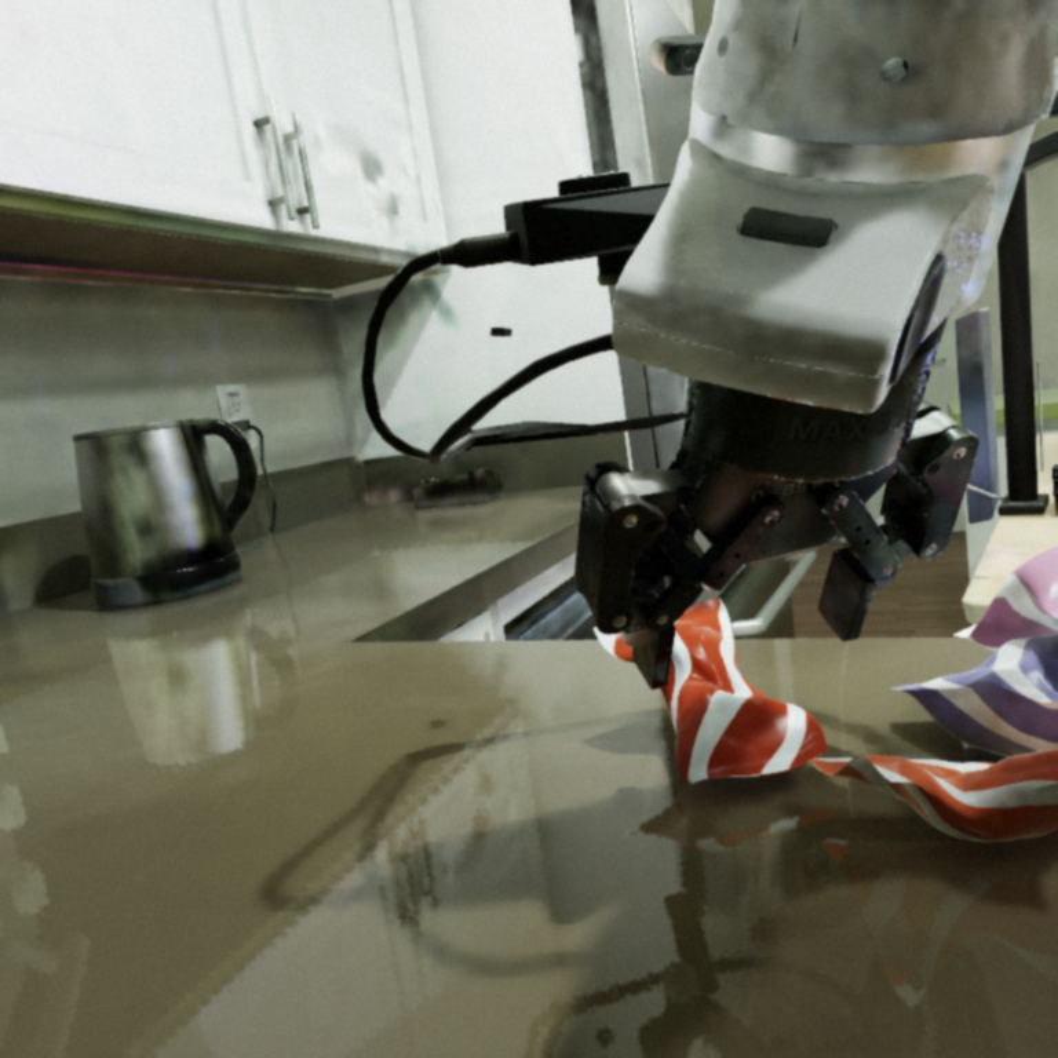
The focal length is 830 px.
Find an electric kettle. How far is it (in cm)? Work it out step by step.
Position in the image: (126, 474)
Endpoints: (159, 421), (180, 567)
Apparent size = sqrt((180 - 159)**2 + (567 - 421)**2) = 148 px
Real size ~ 17.0 cm
Distance = focal length * real size / apparent size = 830 * 17.0 / 148 = 95.3 cm
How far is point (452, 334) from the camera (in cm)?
160.7
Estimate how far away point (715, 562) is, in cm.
29.2
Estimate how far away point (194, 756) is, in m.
0.473
